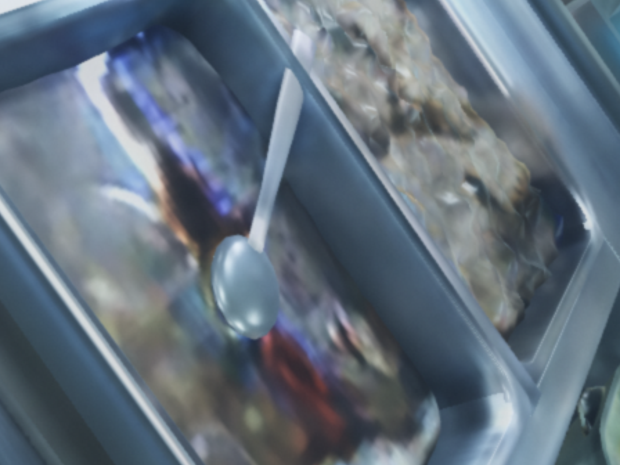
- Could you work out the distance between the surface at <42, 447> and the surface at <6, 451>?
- 27 mm
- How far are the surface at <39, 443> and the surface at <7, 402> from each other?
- 17 mm
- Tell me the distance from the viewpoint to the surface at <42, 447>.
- 335 mm
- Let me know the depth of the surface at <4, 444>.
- 351 mm
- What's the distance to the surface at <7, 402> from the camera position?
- 333 mm
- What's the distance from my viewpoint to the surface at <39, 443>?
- 335 mm
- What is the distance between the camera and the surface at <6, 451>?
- 354 mm
